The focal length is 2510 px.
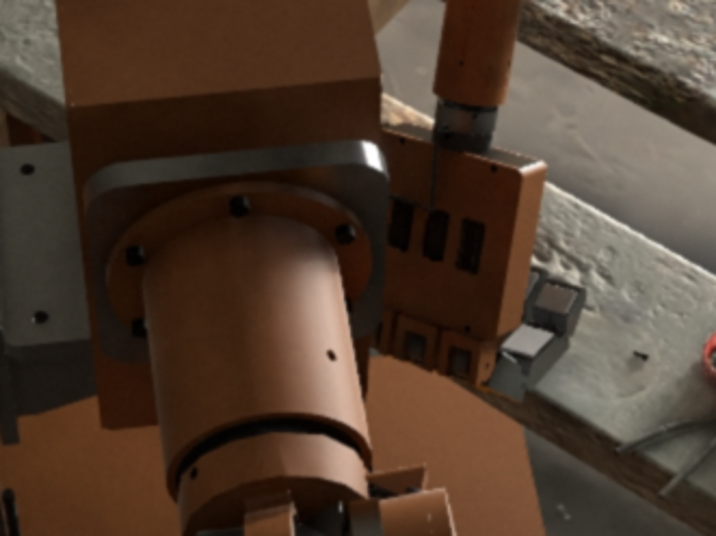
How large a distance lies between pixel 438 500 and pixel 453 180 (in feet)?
1.874

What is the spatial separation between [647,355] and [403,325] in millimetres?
228

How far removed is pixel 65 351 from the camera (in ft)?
5.021

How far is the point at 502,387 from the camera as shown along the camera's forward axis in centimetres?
176.3

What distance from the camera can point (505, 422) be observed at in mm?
2195

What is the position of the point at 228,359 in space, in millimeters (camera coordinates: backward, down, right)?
(-1212, 44, -63)

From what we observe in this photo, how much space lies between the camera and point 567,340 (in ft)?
6.028

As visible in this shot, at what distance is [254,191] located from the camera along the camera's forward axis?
49.23 inches

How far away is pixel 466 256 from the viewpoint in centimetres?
175.2

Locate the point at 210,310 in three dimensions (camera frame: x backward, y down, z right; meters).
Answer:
(-1.232, 0.021, -0.072)

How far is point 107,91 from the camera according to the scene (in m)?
1.256

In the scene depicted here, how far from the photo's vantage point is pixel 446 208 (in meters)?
1.715

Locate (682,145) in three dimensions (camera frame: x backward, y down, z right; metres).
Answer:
(-2.799, -0.134, 0.358)

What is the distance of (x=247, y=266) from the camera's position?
1.244 metres

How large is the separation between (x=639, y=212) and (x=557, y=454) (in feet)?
1.087
